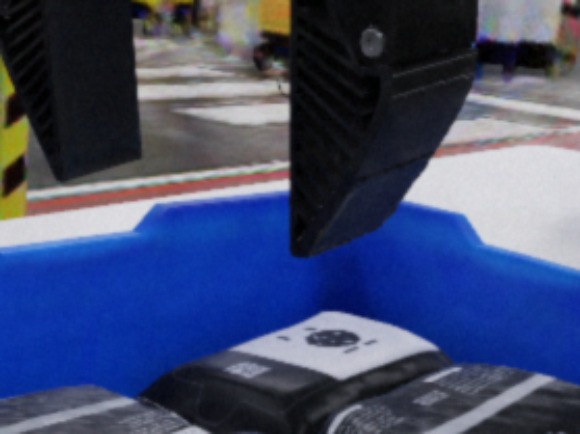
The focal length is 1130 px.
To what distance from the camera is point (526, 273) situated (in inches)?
18.40

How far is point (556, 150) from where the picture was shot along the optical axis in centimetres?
130.2

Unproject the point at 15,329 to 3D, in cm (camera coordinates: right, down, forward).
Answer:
(-9.9, 4.0, 40.1)

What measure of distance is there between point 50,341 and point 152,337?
0.162 ft

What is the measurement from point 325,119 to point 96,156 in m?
0.09

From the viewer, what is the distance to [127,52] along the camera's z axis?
28.3 centimetres

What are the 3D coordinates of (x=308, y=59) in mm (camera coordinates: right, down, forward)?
(3, -29, 213)

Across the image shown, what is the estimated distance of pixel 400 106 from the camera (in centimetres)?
20.3

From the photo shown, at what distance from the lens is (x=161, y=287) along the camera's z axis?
454 mm

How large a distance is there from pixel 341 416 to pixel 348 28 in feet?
0.68

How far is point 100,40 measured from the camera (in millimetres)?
276

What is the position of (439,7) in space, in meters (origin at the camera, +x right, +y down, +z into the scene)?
(0.026, -0.037, 0.204)

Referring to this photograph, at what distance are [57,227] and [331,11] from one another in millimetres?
553

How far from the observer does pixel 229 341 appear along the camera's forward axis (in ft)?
1.58

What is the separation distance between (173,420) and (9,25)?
14.3cm

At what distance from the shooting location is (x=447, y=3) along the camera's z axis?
0.675 feet

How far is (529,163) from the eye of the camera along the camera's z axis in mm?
1193
